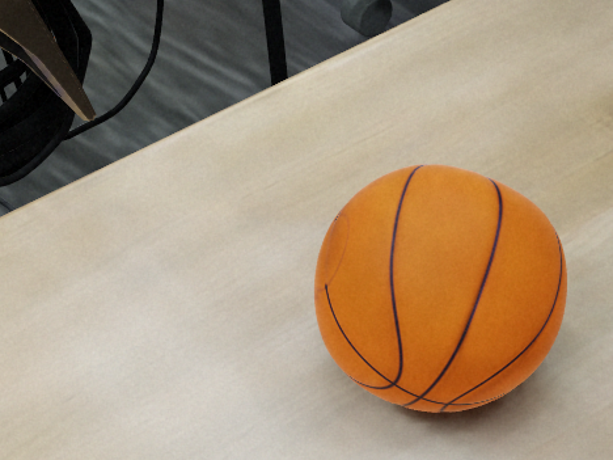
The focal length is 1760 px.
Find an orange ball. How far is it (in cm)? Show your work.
Location: (431, 285)
Endpoints: (319, 249), (559, 329)
Span in pixels = √((559 − 319)² + (329 − 249)²) = 253 px
Physical span ≈ 8.6 cm
Depth = focal length × physical span / span in pixels = 1760 × 8.6 / 253 = 59.8 cm
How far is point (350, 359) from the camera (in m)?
0.613
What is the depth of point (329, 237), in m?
0.623
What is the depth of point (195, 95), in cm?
243.5
